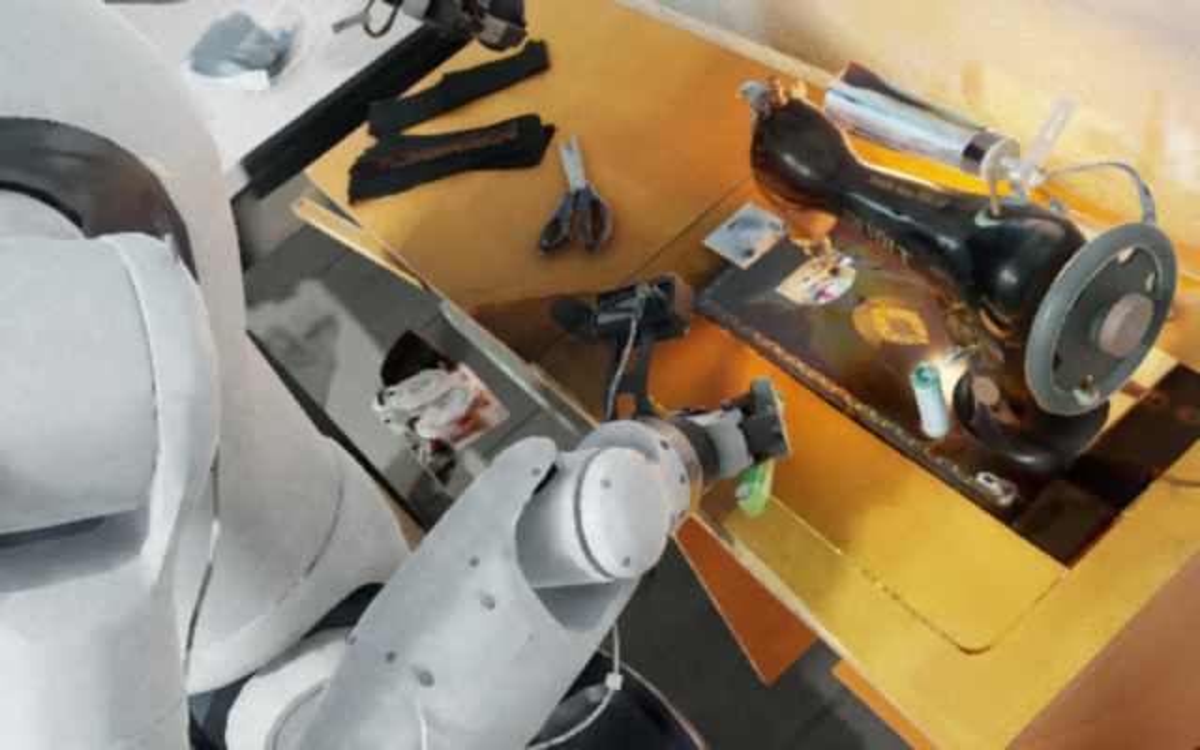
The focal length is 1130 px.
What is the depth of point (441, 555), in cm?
59.4
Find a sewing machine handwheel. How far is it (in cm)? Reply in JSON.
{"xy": [1107, 315], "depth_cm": 67.5}
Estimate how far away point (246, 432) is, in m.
0.693
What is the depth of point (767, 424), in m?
0.769
